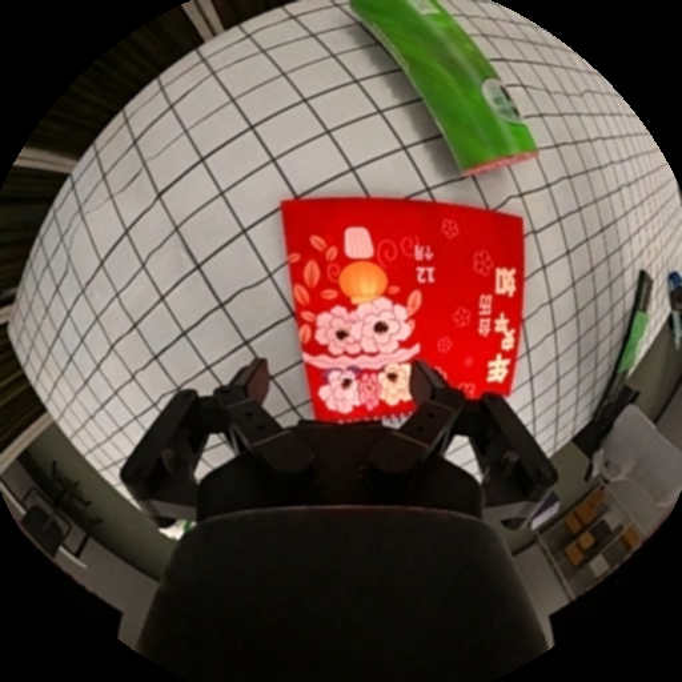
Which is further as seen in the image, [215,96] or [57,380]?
[57,380]

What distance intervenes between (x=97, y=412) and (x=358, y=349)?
0.345m

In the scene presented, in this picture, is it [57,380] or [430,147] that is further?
[57,380]

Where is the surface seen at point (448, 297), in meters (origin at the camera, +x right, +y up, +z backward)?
(0.085, 0.034, -0.191)

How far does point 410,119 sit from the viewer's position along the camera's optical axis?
14.5cm

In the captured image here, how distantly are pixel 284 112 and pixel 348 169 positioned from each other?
7.3cm

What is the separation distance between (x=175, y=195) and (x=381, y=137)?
17.0cm

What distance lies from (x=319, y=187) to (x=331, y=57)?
5.20 inches

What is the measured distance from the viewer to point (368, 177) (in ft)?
0.535

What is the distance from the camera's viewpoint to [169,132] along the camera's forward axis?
0.433 feet

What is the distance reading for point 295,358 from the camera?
20.9 centimetres

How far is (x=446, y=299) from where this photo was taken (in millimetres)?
191

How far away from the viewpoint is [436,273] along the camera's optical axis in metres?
0.184

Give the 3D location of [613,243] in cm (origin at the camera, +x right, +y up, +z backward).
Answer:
(35.9, 12.9, -18.1)

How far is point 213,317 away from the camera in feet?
0.632

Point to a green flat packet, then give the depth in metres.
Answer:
(626, 364), 0.228 metres

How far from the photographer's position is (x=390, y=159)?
158 millimetres

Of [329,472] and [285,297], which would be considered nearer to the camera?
[329,472]
